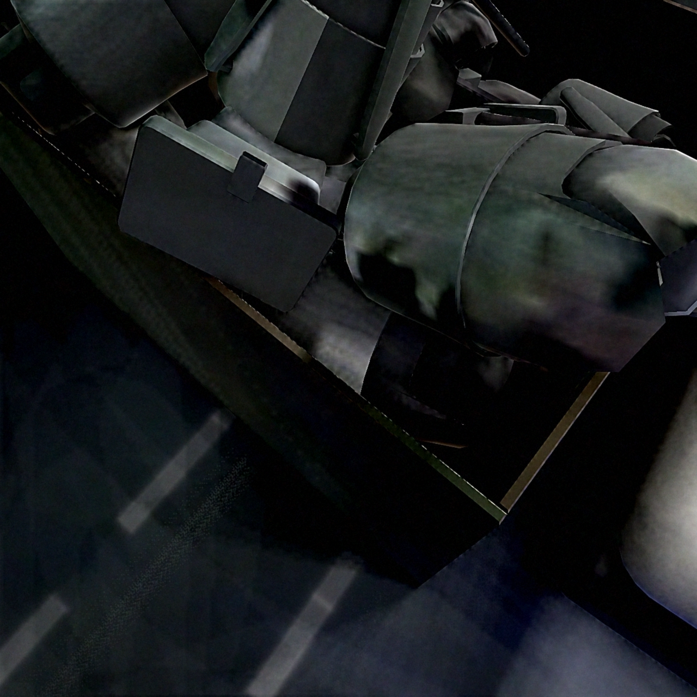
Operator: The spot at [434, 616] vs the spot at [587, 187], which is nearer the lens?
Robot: spot at [587, 187]
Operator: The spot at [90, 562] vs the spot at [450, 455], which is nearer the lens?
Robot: spot at [450, 455]
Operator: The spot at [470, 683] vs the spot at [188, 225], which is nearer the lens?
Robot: spot at [188, 225]
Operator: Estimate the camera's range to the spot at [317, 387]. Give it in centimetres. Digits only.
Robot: 24.2
